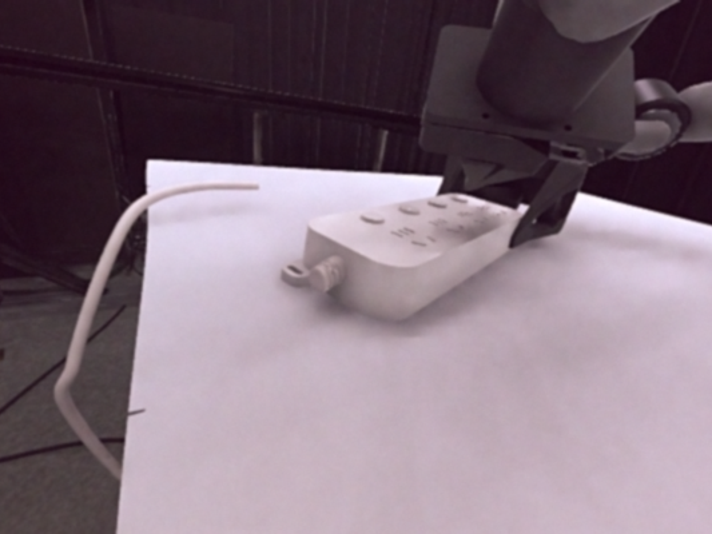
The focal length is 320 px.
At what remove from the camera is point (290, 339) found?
123 millimetres

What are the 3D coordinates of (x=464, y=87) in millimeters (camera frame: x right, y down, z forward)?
(57, -96, 171)

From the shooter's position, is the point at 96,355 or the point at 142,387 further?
the point at 96,355

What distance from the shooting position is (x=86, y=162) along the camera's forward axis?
1093mm

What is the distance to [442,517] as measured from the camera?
0.076m

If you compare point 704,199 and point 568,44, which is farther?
point 704,199

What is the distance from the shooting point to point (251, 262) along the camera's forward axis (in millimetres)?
177

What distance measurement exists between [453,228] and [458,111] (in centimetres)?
6.6

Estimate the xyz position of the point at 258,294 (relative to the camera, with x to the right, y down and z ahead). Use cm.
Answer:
(-4.7, 1.3, 14.8)

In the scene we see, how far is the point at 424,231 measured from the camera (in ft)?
0.607

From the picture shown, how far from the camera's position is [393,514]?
75mm

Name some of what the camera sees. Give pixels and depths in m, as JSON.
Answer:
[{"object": "white power strip", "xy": [465, 232], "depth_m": 0.196}]

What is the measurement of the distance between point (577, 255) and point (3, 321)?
1.471m

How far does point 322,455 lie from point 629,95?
21.9 centimetres

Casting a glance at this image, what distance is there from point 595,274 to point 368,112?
1.128 metres

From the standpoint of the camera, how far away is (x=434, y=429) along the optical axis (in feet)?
0.323

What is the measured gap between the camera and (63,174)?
1073 mm

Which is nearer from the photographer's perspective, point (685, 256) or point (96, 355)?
point (685, 256)
